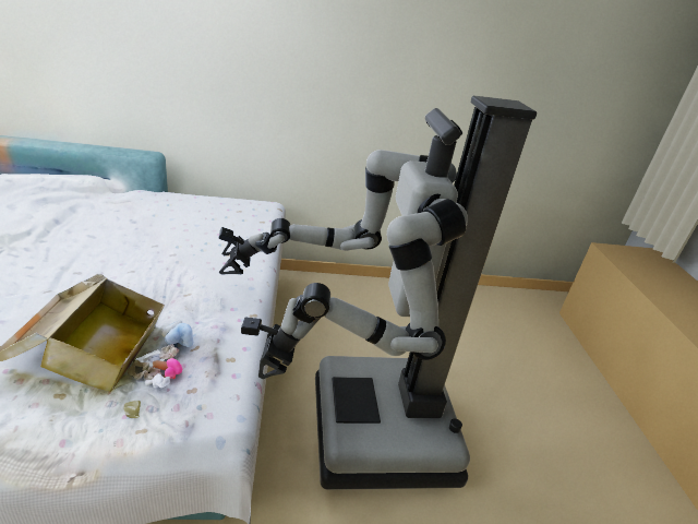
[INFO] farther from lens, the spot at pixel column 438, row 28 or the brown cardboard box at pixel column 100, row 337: The spot at pixel column 438, row 28.
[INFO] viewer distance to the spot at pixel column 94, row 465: 1.0 m.
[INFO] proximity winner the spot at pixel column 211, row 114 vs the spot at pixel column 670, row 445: The spot at pixel column 670, row 445.
